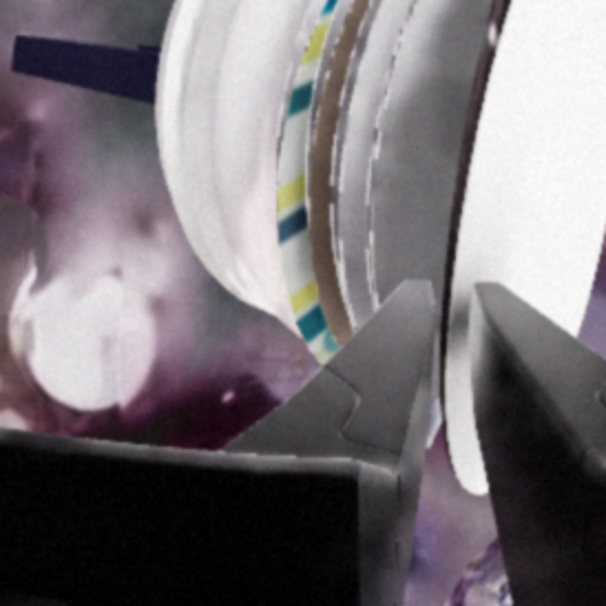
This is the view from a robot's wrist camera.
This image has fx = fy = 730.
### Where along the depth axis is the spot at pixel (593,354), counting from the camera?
The depth of the spot at pixel (593,354) is 7.8 centimetres.

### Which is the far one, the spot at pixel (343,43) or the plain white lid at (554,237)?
Of the spot at pixel (343,43) and the plain white lid at (554,237), the one with the larger depth is the plain white lid at (554,237).

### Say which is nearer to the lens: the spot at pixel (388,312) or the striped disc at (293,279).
Between the spot at pixel (388,312) and the striped disc at (293,279), the lens is nearest to the spot at pixel (388,312).

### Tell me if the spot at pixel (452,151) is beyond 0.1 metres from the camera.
Yes

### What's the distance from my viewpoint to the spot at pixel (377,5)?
The camera is separated from the spot at pixel (377,5) by 12.8 centimetres.

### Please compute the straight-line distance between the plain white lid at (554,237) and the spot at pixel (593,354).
The Euclidean distance from the plain white lid at (554,237) to the spot at pixel (593,354) measures 7.9 centimetres.

